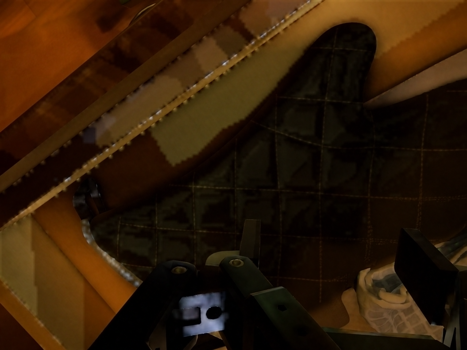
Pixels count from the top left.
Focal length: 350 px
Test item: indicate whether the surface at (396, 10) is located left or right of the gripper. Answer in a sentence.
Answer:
To center on the surface at (396, 10), the arm must translate right.
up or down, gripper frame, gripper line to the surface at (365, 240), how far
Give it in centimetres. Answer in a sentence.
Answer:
To line the gripper up with the surface at (365, 240) in its own frame, it must move 4.6 cm down.
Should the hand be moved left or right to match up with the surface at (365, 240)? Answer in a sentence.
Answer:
To bring the tool in line with the surface at (365, 240), nudge it right.
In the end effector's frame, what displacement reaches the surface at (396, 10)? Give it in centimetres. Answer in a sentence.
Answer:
The TCP reaches the surface at (396, 10) after a tool-frame translation of 6.4 cm right, 11.7 cm up and 13.0 cm forward.
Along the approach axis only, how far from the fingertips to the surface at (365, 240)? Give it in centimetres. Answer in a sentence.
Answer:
Measured along the approach axis, the fingertips are short of the surface at (365, 240) by 9.3 cm.
